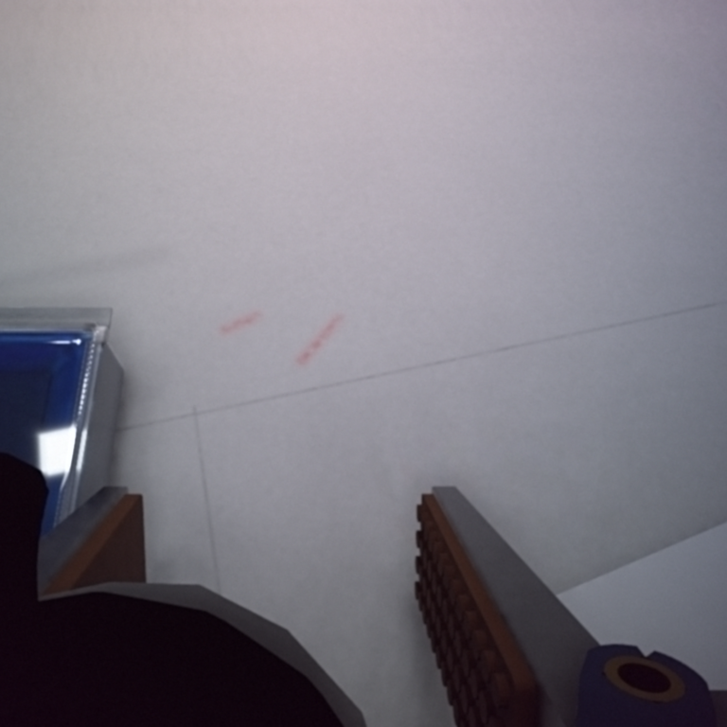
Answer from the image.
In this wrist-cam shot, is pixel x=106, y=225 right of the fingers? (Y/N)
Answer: N
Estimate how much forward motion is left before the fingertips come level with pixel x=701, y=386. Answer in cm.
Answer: 3.1 cm
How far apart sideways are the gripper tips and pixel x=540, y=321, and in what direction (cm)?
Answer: 6.0 cm right
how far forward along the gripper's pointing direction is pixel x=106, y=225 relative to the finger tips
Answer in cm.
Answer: 5.7 cm
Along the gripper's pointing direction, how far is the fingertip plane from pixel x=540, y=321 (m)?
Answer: 0.041 m
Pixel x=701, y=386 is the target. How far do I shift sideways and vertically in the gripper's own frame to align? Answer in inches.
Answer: 3.7 in right, then 0.9 in up
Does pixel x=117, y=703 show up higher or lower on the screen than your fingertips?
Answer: lower
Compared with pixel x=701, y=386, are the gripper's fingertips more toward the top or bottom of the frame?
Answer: bottom
